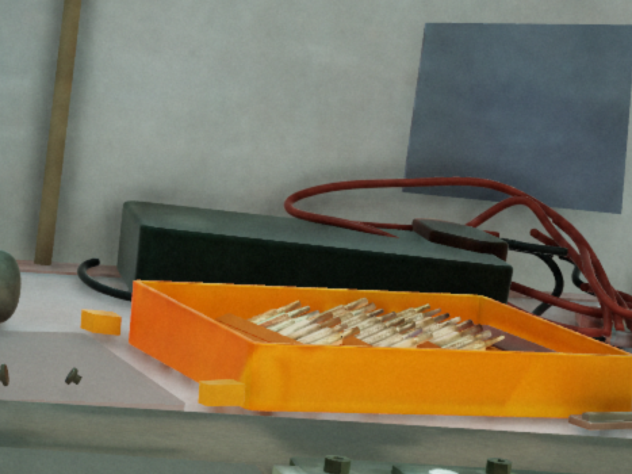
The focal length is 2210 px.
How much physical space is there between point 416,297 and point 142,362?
4.23 inches

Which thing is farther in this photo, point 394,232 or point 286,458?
point 394,232

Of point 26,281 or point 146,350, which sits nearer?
point 146,350

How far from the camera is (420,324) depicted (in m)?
0.683

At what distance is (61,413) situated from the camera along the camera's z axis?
510 millimetres

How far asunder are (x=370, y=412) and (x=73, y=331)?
0.379 feet

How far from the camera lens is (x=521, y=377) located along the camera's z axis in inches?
24.34

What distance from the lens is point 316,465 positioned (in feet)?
1.558

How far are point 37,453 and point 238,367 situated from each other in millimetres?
126

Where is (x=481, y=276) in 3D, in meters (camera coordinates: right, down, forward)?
(0.056, 0.013, 0.746)

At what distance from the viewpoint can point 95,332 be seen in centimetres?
65.6

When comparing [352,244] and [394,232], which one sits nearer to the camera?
[352,244]

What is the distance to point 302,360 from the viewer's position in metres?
0.586

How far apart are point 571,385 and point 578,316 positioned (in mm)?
185

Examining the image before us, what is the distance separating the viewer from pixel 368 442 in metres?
0.522

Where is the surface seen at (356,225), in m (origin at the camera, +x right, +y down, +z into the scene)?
(0.015, -0.004, 0.794)

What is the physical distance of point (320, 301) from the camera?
686mm
